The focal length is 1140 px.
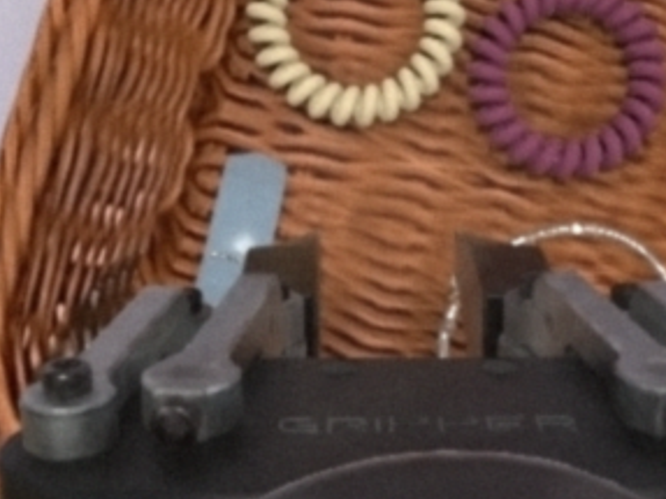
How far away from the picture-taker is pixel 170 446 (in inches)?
4.73

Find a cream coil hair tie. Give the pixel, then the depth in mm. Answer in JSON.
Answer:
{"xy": [430, 84], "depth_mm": 277}

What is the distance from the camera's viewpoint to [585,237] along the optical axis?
11.11 inches

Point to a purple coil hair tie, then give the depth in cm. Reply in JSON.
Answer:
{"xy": [523, 142], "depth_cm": 27.4}

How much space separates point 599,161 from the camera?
279mm

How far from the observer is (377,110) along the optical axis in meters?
0.282

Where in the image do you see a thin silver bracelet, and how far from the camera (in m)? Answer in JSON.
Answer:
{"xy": [581, 228], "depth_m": 0.279}

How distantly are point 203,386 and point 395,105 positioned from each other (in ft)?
0.538

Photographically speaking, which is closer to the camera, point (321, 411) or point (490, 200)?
point (321, 411)

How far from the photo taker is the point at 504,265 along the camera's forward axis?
0.625ft

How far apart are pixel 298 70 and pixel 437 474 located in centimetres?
19.6

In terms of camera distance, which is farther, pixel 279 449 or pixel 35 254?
pixel 35 254

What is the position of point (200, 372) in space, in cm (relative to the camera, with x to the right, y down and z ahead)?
(-1.5, 1.3, 12.6)

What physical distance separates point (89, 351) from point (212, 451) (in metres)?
0.021

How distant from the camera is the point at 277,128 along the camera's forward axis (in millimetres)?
285

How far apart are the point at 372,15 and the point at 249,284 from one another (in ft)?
0.487

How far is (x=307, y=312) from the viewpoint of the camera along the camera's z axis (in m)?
0.178

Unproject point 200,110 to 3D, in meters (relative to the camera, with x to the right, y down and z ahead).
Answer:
(-0.033, -0.034, 0.279)

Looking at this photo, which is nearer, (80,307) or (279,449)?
(279,449)

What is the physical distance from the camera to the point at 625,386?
124mm
